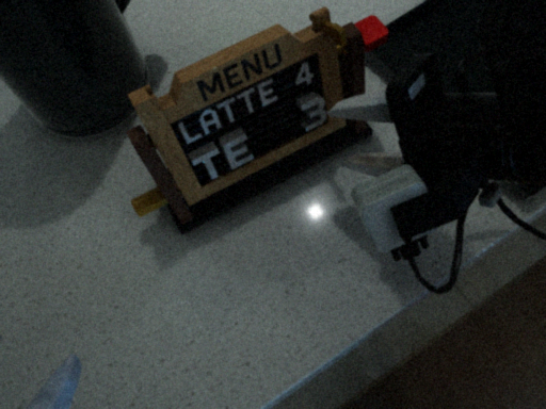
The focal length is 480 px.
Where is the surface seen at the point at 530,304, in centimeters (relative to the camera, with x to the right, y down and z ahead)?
(64.1, 24.8, 118.8)

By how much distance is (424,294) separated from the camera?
41.9 centimetres

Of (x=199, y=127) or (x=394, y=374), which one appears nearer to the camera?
(x=199, y=127)

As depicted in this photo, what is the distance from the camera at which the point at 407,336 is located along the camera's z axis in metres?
1.183

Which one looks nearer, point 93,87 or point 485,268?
point 93,87

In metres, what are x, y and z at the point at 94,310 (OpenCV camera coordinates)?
(-0.163, 0.097, 0.435)

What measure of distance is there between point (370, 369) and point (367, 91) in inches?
33.09

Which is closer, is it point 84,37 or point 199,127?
point 199,127

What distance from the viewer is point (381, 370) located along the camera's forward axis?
1155 millimetres

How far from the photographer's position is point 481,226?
43.5 cm

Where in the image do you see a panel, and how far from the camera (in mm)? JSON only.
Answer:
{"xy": [280, 112], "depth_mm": 417}

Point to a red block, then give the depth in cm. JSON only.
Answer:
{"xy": [370, 30], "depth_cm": 40.4}

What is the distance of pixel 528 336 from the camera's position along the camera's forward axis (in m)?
1.157

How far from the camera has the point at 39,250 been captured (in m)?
0.467

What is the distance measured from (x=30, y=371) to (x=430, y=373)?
96.8 cm

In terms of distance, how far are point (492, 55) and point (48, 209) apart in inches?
16.86

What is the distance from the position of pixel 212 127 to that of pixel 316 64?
101 millimetres

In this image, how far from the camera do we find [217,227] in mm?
460

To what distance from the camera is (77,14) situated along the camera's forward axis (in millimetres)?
406
